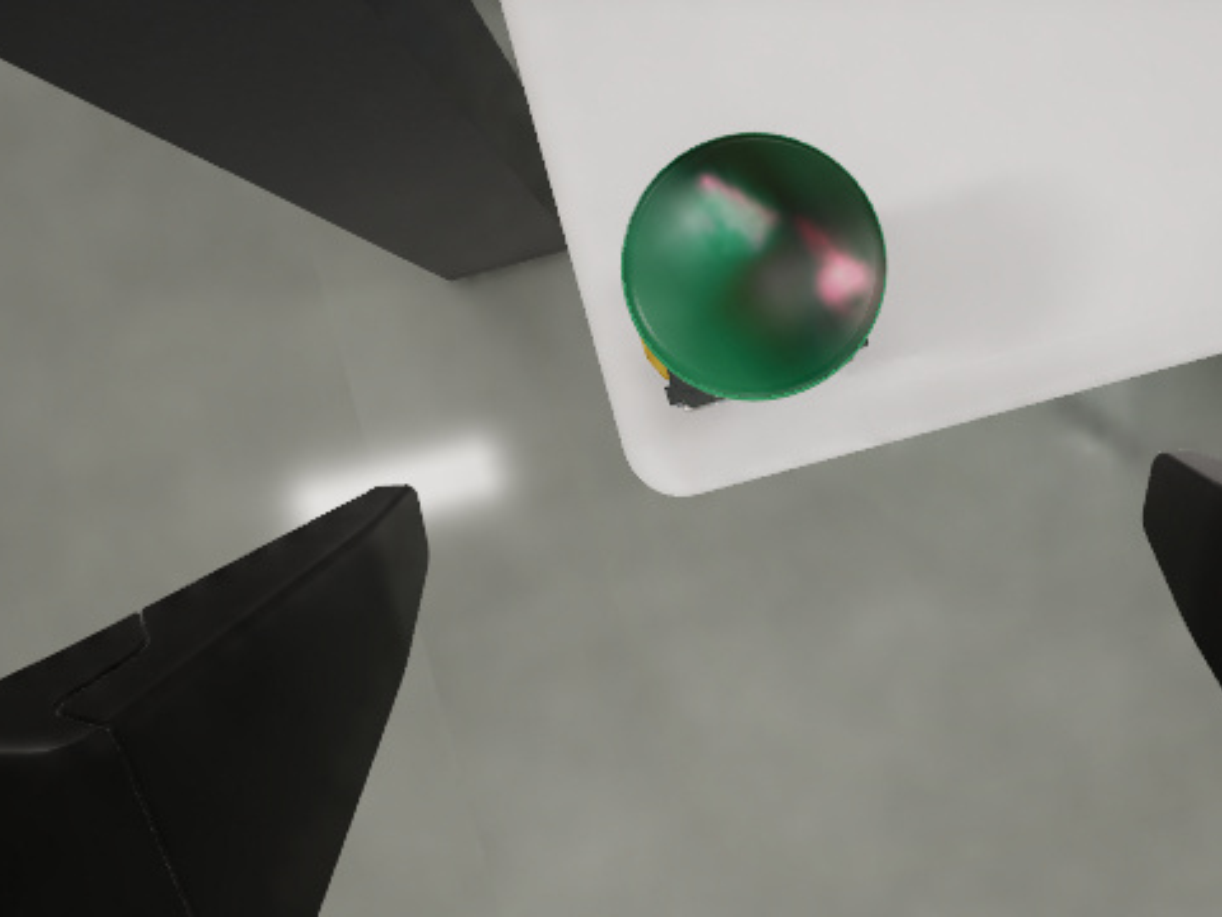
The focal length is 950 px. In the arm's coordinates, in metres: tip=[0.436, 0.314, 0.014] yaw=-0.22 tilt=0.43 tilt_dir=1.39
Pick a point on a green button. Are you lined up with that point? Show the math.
Green button: at (706, 261)
Going straight down, the gripper lands at: (759, 465)
Offset right in the image ≈ -0.009 m
Offset up in the image ≈ 0.034 m
Image right, in the arm's axes = (cos(yaw), sin(yaw)) = (cos(-0.22), sin(-0.22)) = (0.976, -0.218)
Image up, in the arm's axes = (-sin(yaw), cos(yaw)) = (0.218, 0.976)
Move = offset right × image right + offset up × image up = -0.009 × (0.976, -0.218) + 0.034 × (0.218, 0.976) = (-0.001, 0.035) m
Goal = tip + move = (0.436, 0.314) + (-0.001, 0.035) = (0.435, 0.349) m
Length of the move = √((-0.001)² + 0.035²) = 0.035 m
Lined up (within 0.02 m)? 0.035 ≥ 0.02, so no
